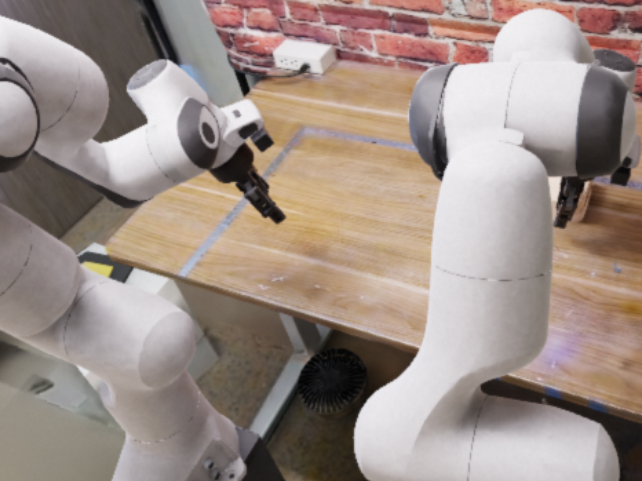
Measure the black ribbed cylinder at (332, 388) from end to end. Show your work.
Real span ≈ 21.7 cm
Endpoints: (332, 348), (332, 420)
Apparent span = 420 - 348 = 72 px
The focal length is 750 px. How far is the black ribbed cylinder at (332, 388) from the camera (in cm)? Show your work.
Distance = focal length · real span / apparent span = 750 · 21.7 / 72 = 226.0 cm
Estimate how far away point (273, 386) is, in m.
2.284
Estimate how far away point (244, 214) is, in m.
1.553
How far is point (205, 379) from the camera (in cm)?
234.0
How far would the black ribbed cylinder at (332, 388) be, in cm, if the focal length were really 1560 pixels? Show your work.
Distance = focal length · real span / apparent span = 1560 · 21.7 / 72 = 470.2 cm
